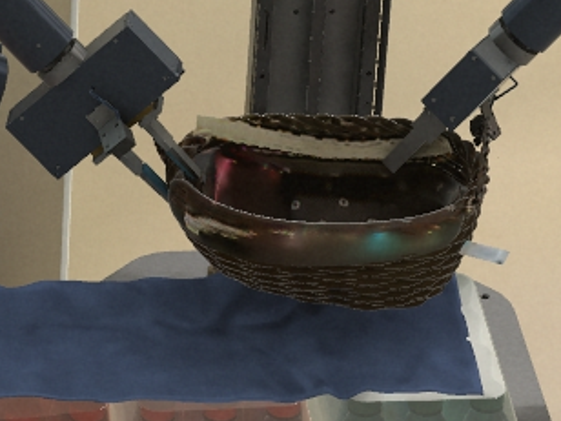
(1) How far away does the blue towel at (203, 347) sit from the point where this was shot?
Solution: 4.48 m from the camera.
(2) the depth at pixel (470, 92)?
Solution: It's about 4.45 m away.
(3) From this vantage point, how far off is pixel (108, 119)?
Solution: About 4.45 m.
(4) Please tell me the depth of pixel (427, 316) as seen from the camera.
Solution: Around 4.55 m.
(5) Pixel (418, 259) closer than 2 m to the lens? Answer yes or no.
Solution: No.
